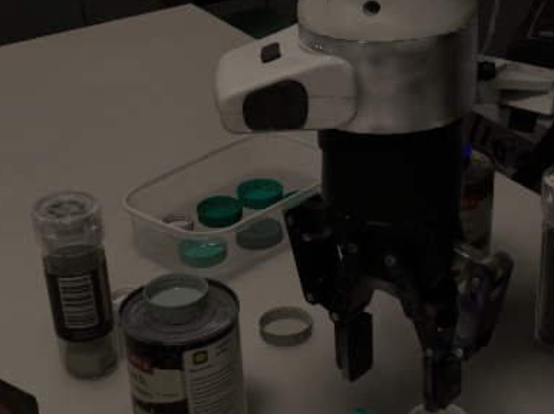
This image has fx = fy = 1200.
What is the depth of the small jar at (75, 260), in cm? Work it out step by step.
Real span ≈ 14.0 cm
Opposite edges: (62, 190), (97, 379)
Span in the image = √((97 − 62)² + (379 − 190)²) = 192 px
Distance from the camera = focal length × real span ÷ span in the image = 1200 × 14.0 ÷ 192 = 87.5 cm
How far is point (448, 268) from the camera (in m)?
0.639
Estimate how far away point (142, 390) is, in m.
0.741
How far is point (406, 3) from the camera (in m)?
0.544
